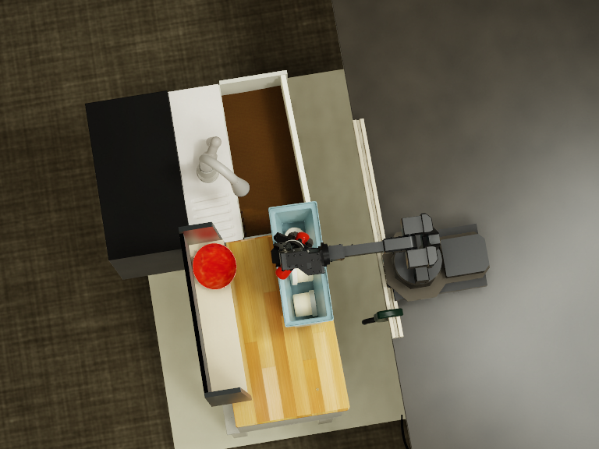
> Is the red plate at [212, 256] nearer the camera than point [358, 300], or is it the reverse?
the red plate at [212, 256]
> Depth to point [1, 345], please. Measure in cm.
about 494 cm
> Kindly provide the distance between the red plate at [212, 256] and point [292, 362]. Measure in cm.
about 30 cm
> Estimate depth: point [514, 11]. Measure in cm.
about 436 cm
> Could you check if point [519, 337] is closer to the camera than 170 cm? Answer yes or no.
no
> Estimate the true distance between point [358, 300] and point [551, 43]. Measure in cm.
about 95 cm
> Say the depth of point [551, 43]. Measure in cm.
about 435 cm
